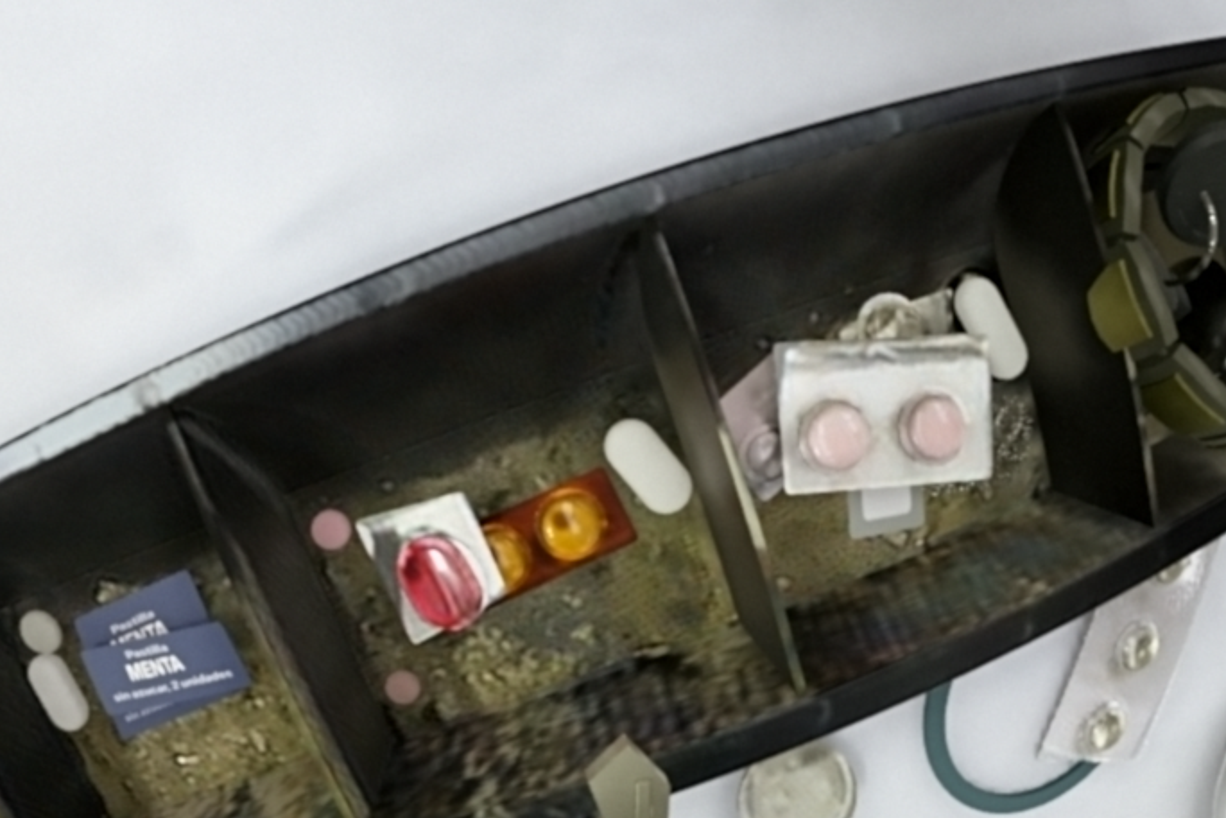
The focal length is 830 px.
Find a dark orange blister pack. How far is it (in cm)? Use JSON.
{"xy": [599, 517], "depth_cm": 13.6}
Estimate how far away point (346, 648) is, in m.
0.140
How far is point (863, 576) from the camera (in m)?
0.139
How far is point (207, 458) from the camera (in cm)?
11.2
